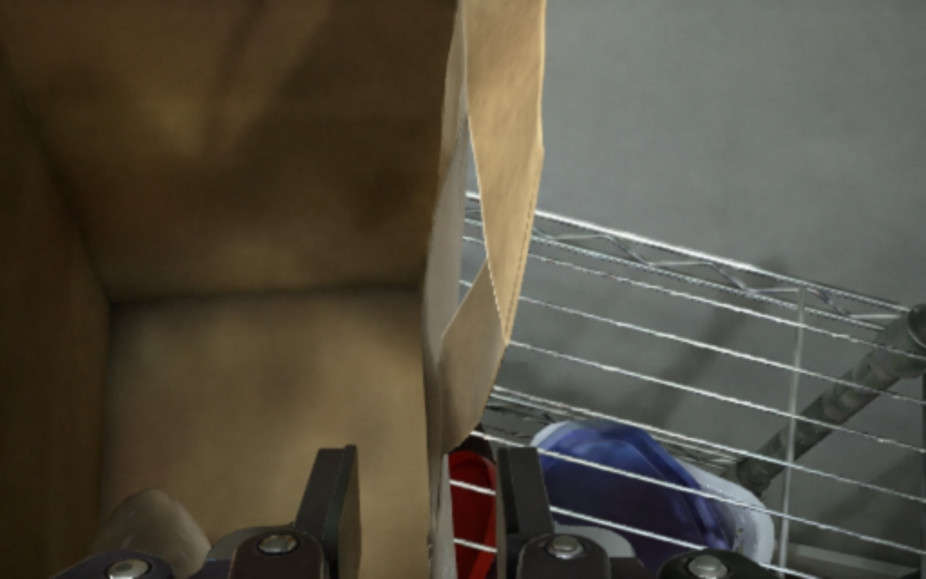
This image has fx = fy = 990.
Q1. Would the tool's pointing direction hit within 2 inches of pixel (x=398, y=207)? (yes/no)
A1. yes

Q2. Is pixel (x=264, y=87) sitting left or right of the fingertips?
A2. left

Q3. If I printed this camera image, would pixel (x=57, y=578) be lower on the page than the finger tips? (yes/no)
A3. yes

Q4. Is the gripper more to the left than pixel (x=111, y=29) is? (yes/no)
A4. no

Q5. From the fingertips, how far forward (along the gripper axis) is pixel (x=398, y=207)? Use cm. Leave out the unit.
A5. 34.0

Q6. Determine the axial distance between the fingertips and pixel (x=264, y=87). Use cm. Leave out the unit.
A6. 25.4

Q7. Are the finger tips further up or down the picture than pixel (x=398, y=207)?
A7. down

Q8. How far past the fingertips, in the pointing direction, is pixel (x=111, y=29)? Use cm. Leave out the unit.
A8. 21.6

